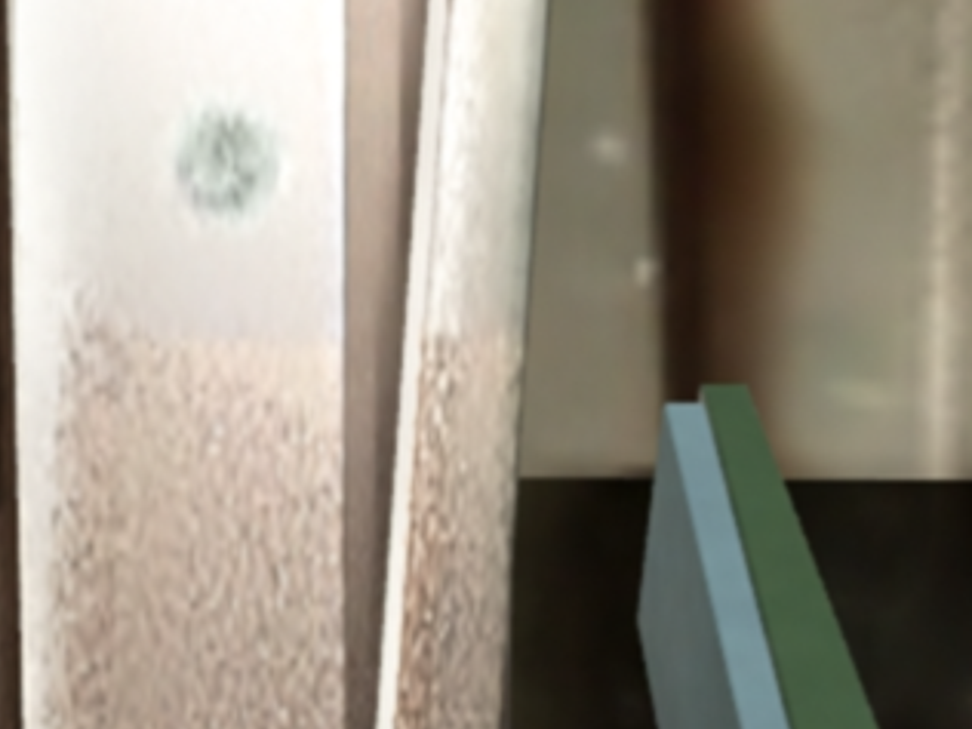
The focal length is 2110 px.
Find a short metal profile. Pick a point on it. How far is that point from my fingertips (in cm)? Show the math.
Where the fingertips would meet: at (251, 513), depth ≈ 16.9 cm
Short metal profile: at (127, 26), depth ≈ 18.1 cm
Forward = object depth - fingertip depth = 18.1 - 16.9 = 1.2 cm
Right of the fingertips ≈ -1.1 cm
Down from the fingertips ≈ -4.1 cm
Distance = √(forward² + right² + down²) = √(1.2² + (-1.1)² + (-4.1)²) = 4.4 cm
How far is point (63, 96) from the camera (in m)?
0.180
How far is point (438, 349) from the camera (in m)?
0.189
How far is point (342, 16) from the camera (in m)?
0.183
